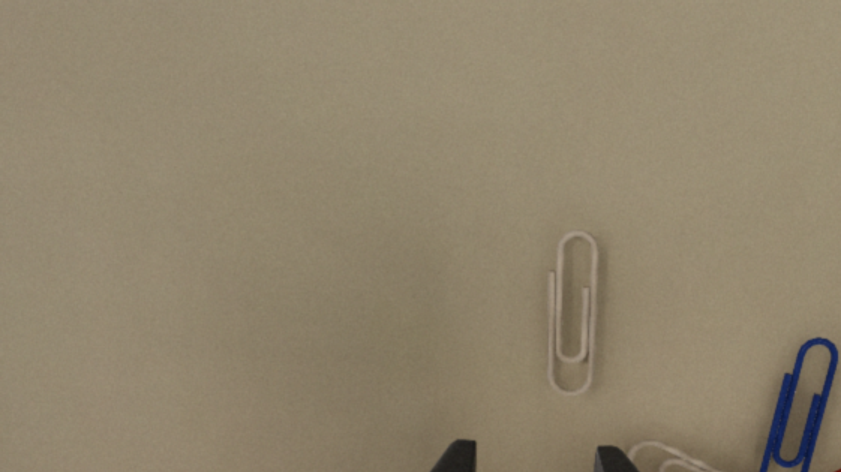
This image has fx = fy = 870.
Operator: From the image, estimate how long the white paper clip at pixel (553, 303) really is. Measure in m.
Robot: The true length of the white paper clip at pixel (553, 303), not its pixel size, is 0.027 meters.
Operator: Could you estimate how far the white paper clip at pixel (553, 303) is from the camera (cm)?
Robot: The white paper clip at pixel (553, 303) appears at a camera distance of 13.3 centimeters.
